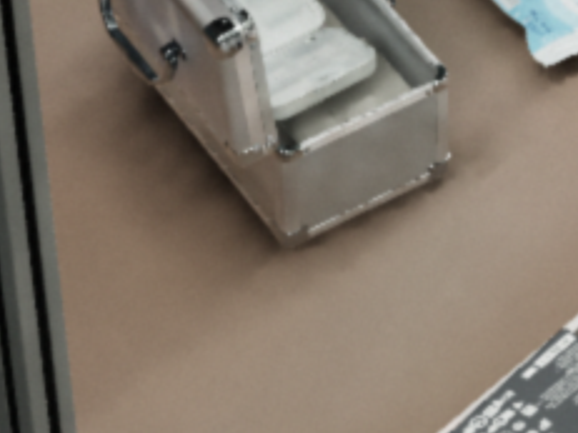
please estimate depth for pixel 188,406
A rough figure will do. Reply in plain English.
From where the picture was taken, pixel 188,406 is about 4.0 m away.

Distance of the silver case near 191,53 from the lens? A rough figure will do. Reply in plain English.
The estimated depth of the silver case near 191,53 from the camera is 4.0 m.

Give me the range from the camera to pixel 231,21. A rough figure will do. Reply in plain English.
In camera coordinates, pixel 231,21 has a depth of 3.9 m.

